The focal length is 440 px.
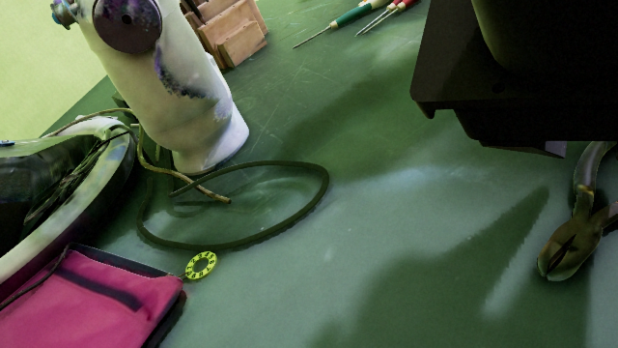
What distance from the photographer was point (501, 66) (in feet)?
0.481

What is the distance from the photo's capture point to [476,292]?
20.1 centimetres

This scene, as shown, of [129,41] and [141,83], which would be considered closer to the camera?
[129,41]

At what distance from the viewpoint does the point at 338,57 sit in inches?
17.79

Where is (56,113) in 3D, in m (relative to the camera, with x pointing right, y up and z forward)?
(-0.380, 0.091, 0.665)

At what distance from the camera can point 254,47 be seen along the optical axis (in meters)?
0.552

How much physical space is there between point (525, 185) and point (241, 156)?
8.75 inches

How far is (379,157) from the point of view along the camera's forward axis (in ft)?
0.994

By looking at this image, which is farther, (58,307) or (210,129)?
(210,129)

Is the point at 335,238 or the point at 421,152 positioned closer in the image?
the point at 335,238

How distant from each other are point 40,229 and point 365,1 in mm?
411

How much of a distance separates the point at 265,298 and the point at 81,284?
0.132m

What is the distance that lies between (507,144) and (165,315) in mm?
205

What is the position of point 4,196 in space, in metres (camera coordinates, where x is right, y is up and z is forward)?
(-0.243, -0.018, 0.353)

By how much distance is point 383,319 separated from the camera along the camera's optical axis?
0.208 meters

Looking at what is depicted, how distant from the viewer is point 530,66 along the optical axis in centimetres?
13.2

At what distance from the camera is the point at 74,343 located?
0.816 feet

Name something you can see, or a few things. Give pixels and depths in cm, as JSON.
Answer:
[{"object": "white mini sewing machine", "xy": [195, 109], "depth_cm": 34.2}, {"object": "beige cable", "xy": [141, 159], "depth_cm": 37.3}, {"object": "thin dark wire", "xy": [3, 304], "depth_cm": 29.4}, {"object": "white ring light", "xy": [117, 155], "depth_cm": 39.5}, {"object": "cutting pliers", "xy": [572, 235], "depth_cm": 19.8}, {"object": "dark green cord", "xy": [255, 237], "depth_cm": 28.2}]
